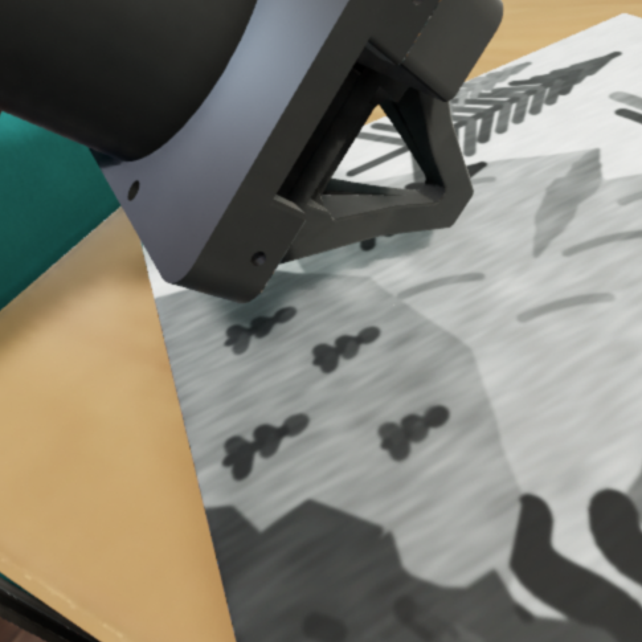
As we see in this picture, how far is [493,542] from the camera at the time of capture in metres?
0.142

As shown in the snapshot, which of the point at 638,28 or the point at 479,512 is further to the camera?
the point at 638,28

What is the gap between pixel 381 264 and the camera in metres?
0.217

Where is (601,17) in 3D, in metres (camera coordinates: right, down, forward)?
(0.193, -0.208, 0.357)

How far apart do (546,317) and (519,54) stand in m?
0.252

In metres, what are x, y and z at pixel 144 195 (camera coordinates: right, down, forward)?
(-0.030, -0.022, 0.102)

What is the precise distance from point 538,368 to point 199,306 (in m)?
0.129

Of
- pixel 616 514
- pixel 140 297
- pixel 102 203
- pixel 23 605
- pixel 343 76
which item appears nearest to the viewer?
pixel 343 76

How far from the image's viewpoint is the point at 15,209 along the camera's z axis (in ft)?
1.007

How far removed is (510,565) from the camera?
0.137 m

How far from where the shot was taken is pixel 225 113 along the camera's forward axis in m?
0.089

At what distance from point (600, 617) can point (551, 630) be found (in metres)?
0.011

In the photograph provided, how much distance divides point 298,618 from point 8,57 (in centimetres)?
12.9

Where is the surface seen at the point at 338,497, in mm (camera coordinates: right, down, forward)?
(5, 46, 161)

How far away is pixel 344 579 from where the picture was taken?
147 millimetres

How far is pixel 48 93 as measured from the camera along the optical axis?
0.090 meters

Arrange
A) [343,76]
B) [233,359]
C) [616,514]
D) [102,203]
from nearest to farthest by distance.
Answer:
[343,76] → [616,514] → [233,359] → [102,203]

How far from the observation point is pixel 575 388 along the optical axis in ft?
0.526

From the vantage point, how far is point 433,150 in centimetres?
14.9

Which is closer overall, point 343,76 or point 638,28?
point 343,76

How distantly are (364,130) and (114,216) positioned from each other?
0.156m

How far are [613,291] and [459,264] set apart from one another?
0.053m

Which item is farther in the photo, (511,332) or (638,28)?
(638,28)
